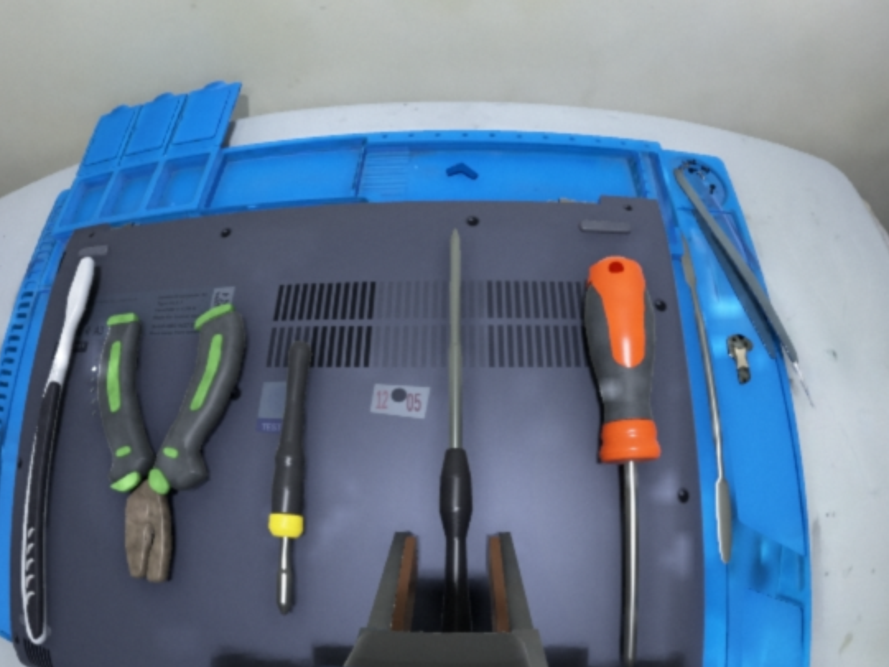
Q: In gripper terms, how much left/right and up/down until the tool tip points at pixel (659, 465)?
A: Right: 8.0 cm / up: 1.4 cm.
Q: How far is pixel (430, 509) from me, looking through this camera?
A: 17.0 cm.
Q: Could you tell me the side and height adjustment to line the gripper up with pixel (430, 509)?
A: Left: 0.9 cm / up: 0.2 cm.
